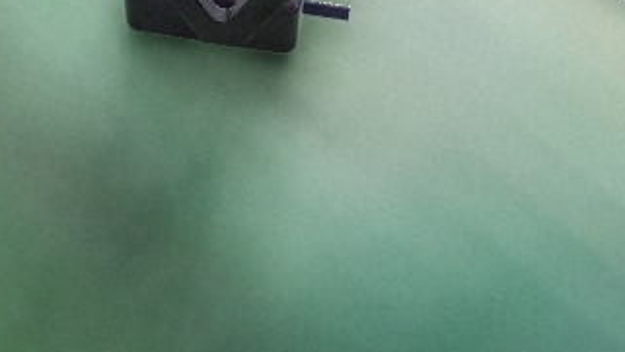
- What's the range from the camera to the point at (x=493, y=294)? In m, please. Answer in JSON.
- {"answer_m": 0.436}
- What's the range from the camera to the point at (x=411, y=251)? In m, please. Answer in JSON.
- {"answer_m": 0.442}
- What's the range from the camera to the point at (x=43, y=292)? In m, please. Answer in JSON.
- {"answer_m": 0.427}
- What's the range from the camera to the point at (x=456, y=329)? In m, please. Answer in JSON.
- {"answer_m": 0.430}
